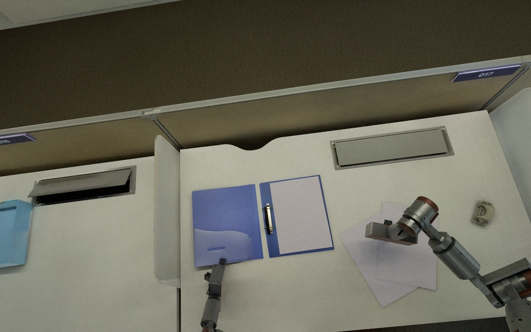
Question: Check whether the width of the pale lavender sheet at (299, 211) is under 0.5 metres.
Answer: Yes

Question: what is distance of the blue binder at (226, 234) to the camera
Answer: About 1.24 metres

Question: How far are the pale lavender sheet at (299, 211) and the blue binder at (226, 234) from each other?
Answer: About 0.31 metres

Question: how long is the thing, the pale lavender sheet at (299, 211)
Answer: About 0.30 metres

